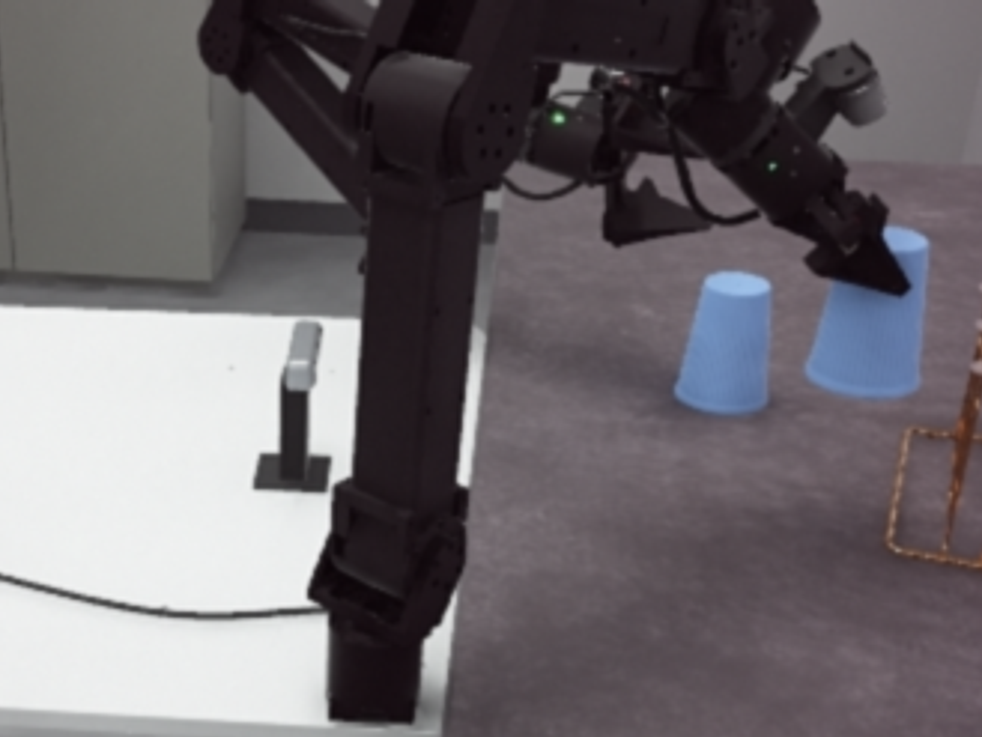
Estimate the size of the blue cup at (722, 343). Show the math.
Real span ≈ 12.1 cm
Edge pixels: (719, 414), (727, 272)
Span in pixels = √((727 - 719)² + (414 - 272)²) = 142 px
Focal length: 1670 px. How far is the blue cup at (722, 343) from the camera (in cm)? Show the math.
Depth = focal length × real span / span in pixels = 1670 × 12.1 / 142 = 142.3 cm
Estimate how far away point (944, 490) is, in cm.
131.1
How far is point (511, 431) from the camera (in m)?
1.407
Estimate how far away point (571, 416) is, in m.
1.431
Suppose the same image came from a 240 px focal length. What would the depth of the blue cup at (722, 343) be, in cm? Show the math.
Depth = focal length × real span / span in pixels = 240 × 12.1 / 142 = 20.5 cm
